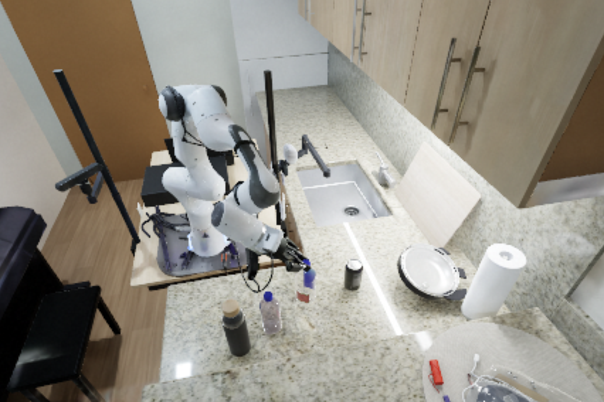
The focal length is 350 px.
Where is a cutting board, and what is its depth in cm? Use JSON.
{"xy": [434, 187], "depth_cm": 152.0}
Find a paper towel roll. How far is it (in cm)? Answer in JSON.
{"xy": [481, 306], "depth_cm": 114.4}
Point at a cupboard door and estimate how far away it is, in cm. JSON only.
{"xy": [400, 29], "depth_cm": 108.4}
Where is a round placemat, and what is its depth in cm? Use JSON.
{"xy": [458, 354], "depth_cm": 99.2}
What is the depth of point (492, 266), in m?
1.043
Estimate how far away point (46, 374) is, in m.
1.557
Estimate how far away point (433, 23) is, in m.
0.914
